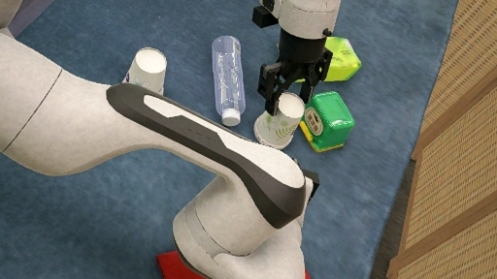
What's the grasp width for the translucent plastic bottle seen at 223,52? It's about 5.4 cm across.
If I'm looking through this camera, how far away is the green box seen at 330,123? 107.9 cm, roughly.
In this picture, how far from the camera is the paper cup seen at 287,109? Estimated at 103.5 cm.
